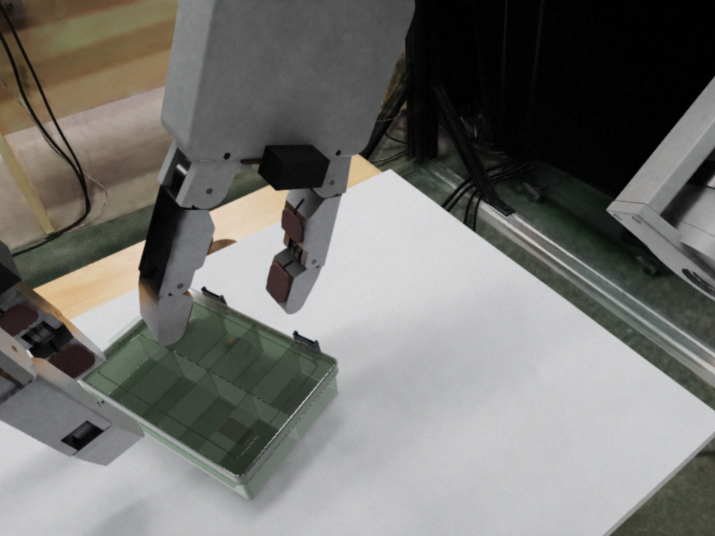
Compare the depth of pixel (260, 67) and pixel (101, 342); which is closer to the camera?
pixel (260, 67)

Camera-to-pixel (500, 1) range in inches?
67in

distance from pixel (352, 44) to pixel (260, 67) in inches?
3in

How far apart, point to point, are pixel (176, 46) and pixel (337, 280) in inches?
14in

